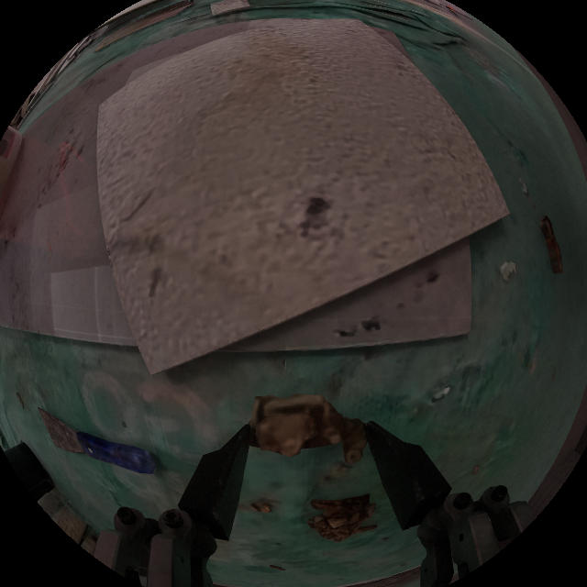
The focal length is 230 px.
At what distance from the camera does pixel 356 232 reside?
12.1 cm

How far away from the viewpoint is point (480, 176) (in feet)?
0.39

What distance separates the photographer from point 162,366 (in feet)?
0.40

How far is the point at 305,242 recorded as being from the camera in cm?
12.1

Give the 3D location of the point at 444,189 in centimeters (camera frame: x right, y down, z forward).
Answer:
(10.3, -7.1, 12.0)

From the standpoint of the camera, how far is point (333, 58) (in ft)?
0.38

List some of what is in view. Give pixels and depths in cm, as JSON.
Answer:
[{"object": "white textured tile", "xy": [226, 235], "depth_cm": 12.0}, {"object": "blue handled putty knife", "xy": [121, 455], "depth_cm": 12.5}]

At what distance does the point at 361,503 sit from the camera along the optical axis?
5.54 inches

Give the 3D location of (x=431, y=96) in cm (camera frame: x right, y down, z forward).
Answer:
(11.8, -16.8, 11.7)

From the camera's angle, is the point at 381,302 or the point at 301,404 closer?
the point at 301,404

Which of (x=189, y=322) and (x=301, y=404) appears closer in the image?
(x=301, y=404)

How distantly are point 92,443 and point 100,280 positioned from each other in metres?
0.17

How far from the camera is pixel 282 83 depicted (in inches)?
4.56

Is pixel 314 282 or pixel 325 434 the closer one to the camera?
pixel 325 434

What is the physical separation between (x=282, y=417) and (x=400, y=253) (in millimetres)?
108

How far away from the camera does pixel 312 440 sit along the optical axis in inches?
3.80

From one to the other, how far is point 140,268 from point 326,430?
0.460 feet

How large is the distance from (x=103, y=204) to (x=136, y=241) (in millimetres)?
51
